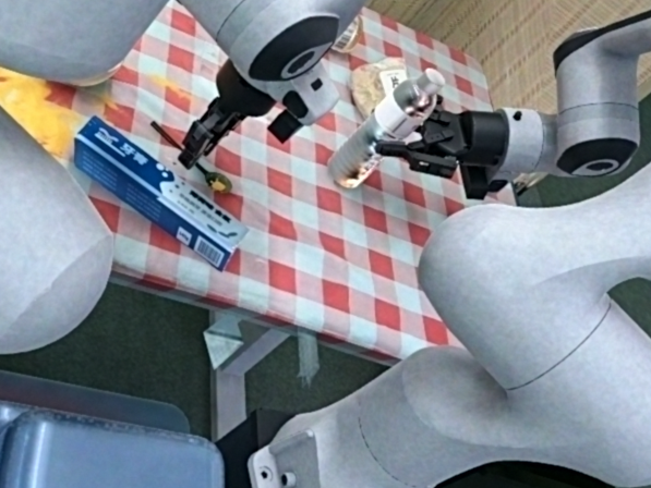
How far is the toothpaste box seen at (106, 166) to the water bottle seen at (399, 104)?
The segment joining the toothpaste box seen at (106, 166) and the water bottle seen at (399, 104) has a length of 39 centimetres.
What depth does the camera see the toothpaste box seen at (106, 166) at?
From the viewpoint of this photo, the toothpaste box seen at (106, 166) is 95 centimetres away.
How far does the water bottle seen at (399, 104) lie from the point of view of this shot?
Measured from the camera, the water bottle seen at (399, 104) is 111 centimetres away.
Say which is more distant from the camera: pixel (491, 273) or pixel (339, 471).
Looking at pixel (491, 273) and pixel (339, 471), the one further back is pixel (339, 471).
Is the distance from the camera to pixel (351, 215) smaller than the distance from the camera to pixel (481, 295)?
Nope.
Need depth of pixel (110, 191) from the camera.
Pixel (110, 191) appears at a camera distance of 97 centimetres.
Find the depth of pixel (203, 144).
Pixel (203, 144) is at a depth of 96 centimetres.
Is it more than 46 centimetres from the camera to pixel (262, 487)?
Yep.
